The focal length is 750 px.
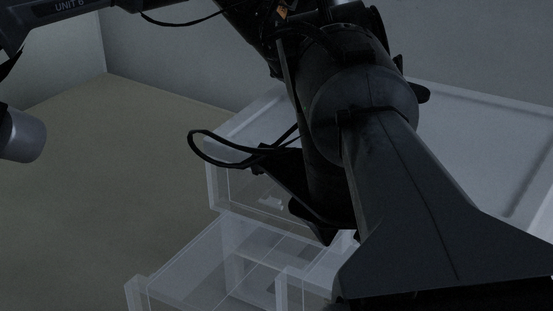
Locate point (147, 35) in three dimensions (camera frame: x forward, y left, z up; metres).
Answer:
(1.416, 0.242, 0.226)

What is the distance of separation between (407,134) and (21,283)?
772 mm

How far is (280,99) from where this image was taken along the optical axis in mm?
893

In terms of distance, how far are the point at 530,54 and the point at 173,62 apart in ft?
2.21

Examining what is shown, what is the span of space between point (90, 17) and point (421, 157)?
125.2 centimetres

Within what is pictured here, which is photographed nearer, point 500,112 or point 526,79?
point 500,112

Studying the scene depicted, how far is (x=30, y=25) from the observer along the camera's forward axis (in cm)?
65.0

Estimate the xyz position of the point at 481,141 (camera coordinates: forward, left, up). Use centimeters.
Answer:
(79.4, -21.7, 1.5)

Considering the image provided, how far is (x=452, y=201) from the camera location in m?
0.29

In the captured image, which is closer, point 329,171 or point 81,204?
point 329,171

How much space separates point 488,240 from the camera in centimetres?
27.0

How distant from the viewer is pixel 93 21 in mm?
1476

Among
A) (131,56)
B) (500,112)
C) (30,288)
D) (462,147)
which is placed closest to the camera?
(462,147)

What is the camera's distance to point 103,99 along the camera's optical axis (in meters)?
1.43

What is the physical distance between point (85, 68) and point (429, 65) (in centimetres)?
72.8

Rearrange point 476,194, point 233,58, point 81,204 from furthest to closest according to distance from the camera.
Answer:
point 233,58
point 81,204
point 476,194

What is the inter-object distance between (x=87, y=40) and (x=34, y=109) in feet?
0.58

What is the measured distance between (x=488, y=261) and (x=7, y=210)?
98.6cm

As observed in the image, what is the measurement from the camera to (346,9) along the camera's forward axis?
0.44 m

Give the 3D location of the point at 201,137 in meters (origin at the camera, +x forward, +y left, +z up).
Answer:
(1.292, 0.129, 0.030)

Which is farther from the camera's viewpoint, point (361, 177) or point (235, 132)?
point (235, 132)

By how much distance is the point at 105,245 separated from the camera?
1042mm

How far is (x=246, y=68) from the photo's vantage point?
1303mm
